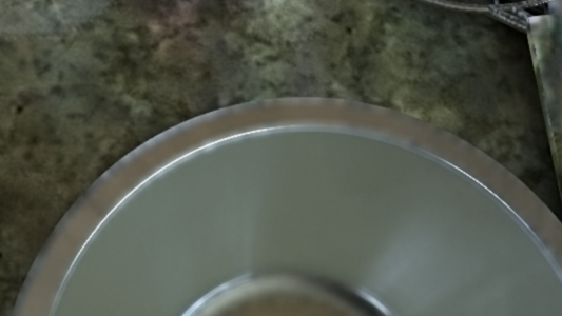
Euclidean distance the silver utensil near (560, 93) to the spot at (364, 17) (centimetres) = 6.4
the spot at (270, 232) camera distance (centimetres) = 23.3
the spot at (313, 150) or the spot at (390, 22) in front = spot at (313, 150)
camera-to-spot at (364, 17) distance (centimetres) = 28.3
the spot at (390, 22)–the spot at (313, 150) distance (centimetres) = 8.3
